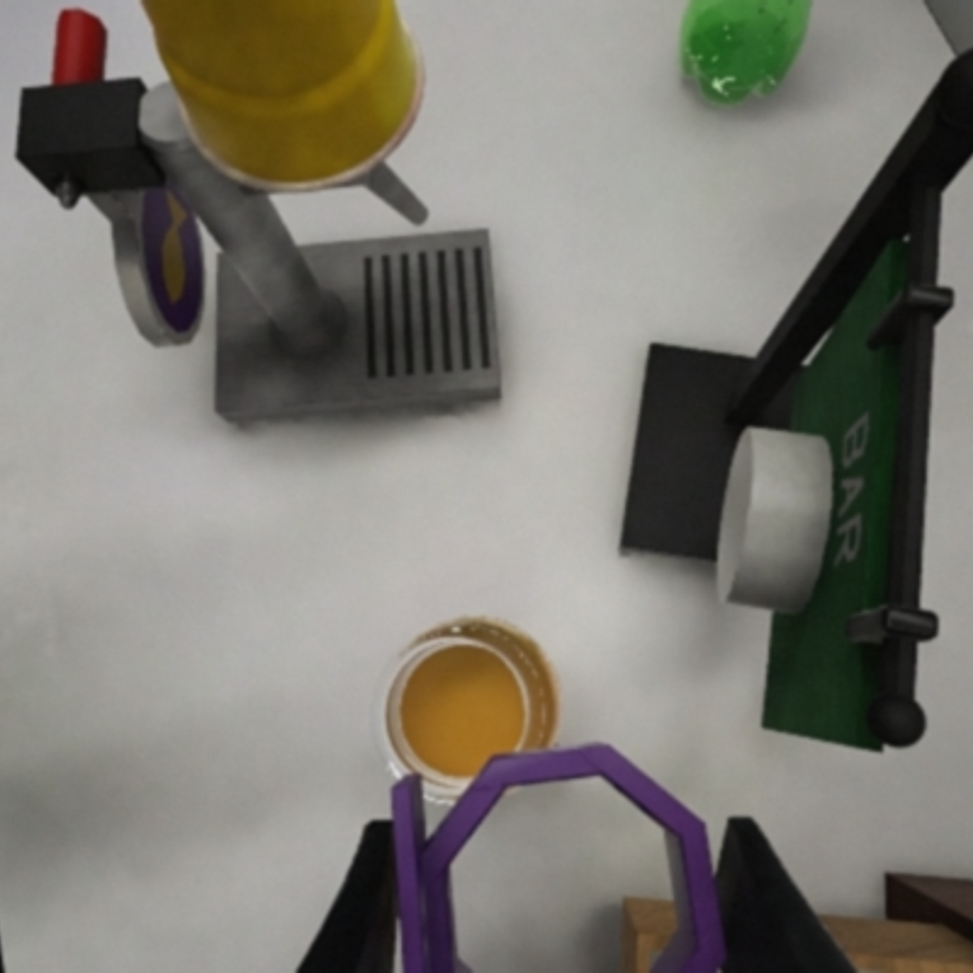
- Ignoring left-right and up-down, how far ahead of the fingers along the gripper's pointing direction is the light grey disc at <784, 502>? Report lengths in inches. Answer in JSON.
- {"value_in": 4.1}
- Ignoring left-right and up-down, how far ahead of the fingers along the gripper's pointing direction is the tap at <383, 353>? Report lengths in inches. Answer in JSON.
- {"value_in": 10.8}
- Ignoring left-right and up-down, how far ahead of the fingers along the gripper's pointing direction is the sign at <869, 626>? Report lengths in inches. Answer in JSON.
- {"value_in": 1.8}
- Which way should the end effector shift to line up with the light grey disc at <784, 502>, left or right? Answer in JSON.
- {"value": "right"}
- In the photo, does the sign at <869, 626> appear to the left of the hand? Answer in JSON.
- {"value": false}
